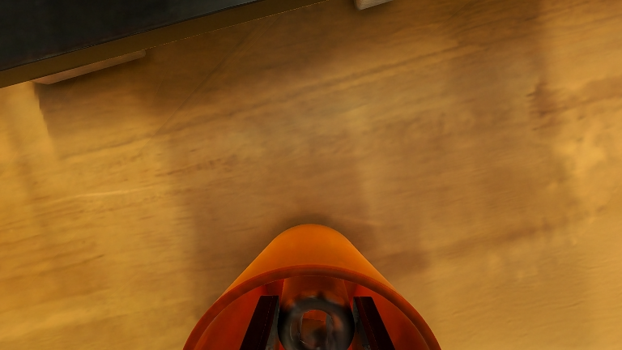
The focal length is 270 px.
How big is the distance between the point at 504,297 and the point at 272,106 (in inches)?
6.91

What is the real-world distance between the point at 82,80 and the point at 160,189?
7.3 centimetres

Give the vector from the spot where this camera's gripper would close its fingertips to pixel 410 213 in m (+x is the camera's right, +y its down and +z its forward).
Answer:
(0.055, -0.033, 0.052)

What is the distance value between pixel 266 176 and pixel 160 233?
0.07m

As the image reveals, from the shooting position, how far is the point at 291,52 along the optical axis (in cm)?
14.6

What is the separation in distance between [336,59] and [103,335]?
0.21 m

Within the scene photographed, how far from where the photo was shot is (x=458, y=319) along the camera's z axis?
0.16 m

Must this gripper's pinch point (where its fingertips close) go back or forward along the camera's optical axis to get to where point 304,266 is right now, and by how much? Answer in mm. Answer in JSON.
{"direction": "back", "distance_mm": 32}

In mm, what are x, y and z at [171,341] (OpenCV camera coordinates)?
(-84, 100, 160)

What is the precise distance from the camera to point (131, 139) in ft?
0.49

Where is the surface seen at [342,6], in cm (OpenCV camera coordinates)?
(1.7, -9.1, 14.4)

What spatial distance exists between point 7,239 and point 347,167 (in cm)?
20.0

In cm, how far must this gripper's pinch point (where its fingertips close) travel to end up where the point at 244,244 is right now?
6.8

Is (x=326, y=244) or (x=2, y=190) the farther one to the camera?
(x=2, y=190)

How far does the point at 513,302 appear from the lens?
0.520 ft

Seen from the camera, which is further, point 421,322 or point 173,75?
point 173,75

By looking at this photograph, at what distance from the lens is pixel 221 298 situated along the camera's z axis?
7.0 centimetres

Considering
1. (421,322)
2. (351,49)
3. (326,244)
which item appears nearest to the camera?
(421,322)

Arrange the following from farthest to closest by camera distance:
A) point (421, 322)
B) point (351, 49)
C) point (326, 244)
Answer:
point (351, 49) > point (326, 244) > point (421, 322)

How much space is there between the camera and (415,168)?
152 mm

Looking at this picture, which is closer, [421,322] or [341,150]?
[421,322]

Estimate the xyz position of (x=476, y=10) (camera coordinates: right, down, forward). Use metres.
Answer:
(0.090, -0.089, 0.145)

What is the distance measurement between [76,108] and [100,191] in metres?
0.05

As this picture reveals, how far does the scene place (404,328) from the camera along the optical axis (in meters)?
0.09

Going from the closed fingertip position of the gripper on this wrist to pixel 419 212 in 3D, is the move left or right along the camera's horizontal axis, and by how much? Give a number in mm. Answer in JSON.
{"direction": "right", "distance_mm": 60}

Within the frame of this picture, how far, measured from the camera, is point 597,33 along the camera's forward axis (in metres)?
0.15

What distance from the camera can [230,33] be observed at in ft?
0.48
